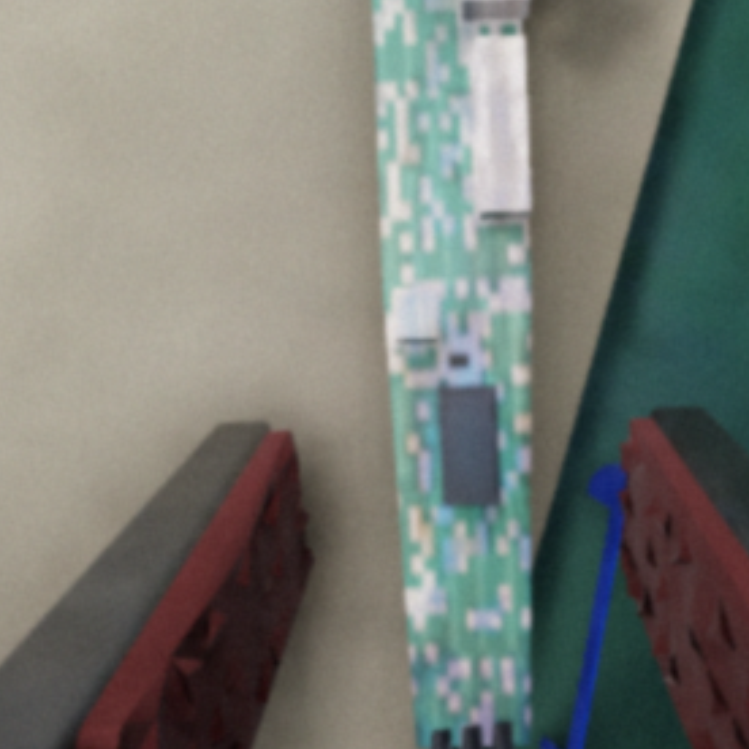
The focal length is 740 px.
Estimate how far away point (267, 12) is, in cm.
8.3
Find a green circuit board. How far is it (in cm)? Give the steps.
Position in the image: (481, 459)
Edge pixels: (394, 414), (531, 409)
Size in the image = √((531 - 394)² + (414 - 409)²) = 137 px
Actual size ≈ 1.4 cm
Depth = focal length × actual size / size in the image = 740 × 1.4 / 137 = 7.6 cm
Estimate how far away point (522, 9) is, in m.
0.072
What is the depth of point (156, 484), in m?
0.078
